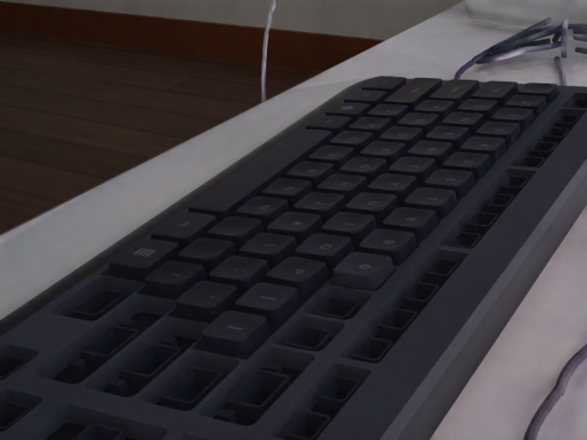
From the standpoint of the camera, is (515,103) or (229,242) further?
(515,103)

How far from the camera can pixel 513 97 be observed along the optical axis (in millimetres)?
472

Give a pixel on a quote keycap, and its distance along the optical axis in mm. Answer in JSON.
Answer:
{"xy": [192, 303], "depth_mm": 318}

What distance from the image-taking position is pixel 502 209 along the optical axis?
0.38 meters

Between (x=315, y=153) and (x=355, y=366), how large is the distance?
0.535ft

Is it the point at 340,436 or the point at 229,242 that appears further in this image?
the point at 229,242

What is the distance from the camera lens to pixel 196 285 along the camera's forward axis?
32.9 cm

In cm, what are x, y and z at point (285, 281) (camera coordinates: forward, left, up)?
(32.7, 0.2, -2.0)

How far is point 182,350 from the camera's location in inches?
12.34

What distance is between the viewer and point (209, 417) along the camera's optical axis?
268mm

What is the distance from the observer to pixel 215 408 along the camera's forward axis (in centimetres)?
27.9

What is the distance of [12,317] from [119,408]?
0.246 feet

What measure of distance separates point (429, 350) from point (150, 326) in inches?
3.43

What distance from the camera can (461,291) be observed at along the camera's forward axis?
0.32 m

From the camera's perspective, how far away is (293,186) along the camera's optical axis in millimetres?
401

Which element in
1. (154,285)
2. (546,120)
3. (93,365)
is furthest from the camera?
(546,120)

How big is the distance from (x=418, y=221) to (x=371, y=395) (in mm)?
102

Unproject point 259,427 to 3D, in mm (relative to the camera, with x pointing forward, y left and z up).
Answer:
(261, 9, -53)
